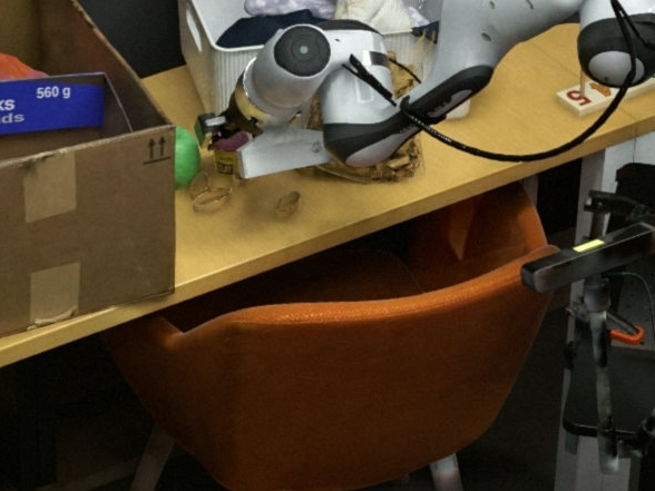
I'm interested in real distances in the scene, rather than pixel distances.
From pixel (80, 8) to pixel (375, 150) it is 1.5 feet.
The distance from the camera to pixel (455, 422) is 14.6 feet.
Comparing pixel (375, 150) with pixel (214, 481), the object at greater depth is pixel (214, 481).
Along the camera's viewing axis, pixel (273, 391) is 13.9 feet out.
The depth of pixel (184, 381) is 14.2 feet.
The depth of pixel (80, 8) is 14.0 feet.
